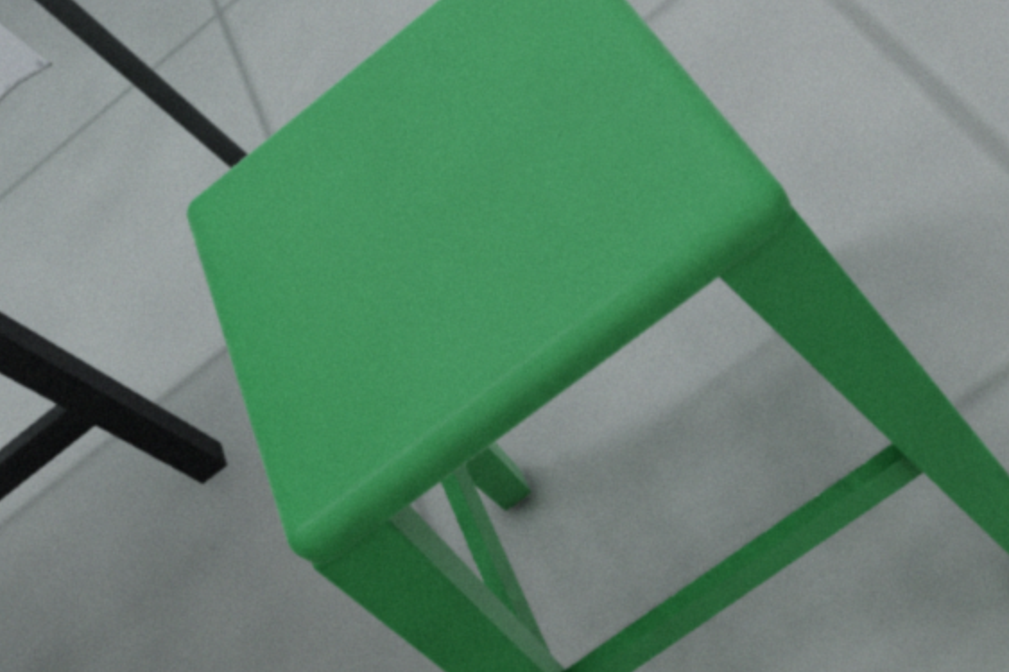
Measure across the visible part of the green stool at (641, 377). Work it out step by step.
Physical size: about 28.1 cm
Endpoints: (362, 605), (815, 236)
Apparent size = sqrt((815 - 362)^2 + (605 - 236)^2) = 584 px
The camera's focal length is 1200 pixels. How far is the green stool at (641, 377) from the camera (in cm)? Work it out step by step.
Distance from the camera = focal length * physical size / apparent size = 1200 * 28.1 / 584 = 57.7 cm
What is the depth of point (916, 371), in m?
0.627
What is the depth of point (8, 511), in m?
1.434
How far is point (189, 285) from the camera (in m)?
1.460
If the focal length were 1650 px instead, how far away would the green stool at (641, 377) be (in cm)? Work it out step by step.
Distance from the camera = focal length * physical size / apparent size = 1650 * 28.1 / 584 = 79.4 cm
